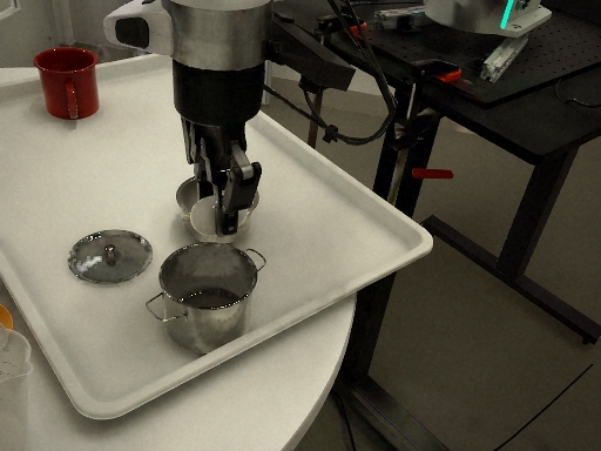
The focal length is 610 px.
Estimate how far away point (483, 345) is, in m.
1.64
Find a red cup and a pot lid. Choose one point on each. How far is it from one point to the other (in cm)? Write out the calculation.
Red cup: at (59, 68), depth ≈ 95.3 cm
Pot lid: at (126, 257), depth ≈ 70.2 cm
Gap across the image ≈ 33.3 cm
Depth gap = 95.3 − 70.2 = 25.1 cm
Straight-line distance = √(gap across the image² + depth gap²) = √(33.3² + 25.1²) = 41.7 cm
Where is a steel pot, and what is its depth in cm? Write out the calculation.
Position in the image: (200, 302)
Edge pixels: (189, 349), (216, 241)
Apparent size = √((216 − 189)² + (349 − 241)²) = 111 px
Physical size ≈ 11.3 cm
Distance = focal length × physical size ÷ apparent size = 610 × 11.3 ÷ 111 = 62.1 cm
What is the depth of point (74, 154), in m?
0.86
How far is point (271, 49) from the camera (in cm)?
48.4
